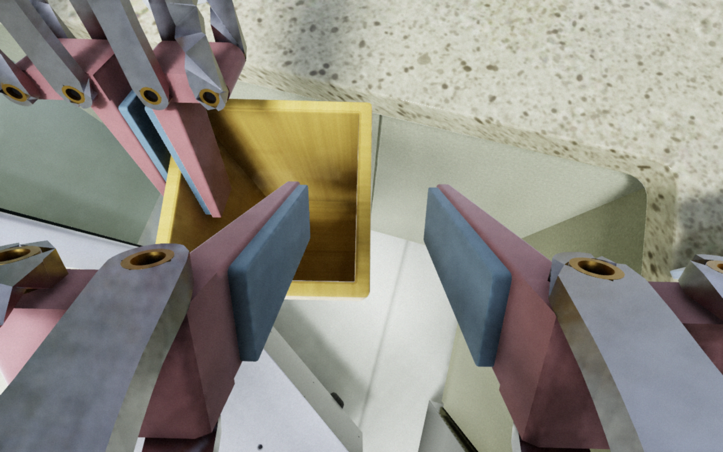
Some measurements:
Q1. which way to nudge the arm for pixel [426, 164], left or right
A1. right

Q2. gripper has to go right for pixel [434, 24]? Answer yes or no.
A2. yes

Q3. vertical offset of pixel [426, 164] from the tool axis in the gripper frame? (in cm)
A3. 5.7 down

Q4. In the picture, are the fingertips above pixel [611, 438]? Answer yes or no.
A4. yes

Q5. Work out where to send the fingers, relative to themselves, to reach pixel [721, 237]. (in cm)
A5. 36.0 to the right, then 9.1 down, then 20.1 forward

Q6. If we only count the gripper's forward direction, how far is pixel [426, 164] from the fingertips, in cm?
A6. 42.8

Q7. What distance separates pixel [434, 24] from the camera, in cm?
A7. 38.9

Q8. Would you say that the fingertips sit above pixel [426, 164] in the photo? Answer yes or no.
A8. no

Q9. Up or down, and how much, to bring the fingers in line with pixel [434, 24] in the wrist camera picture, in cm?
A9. 12.6 up

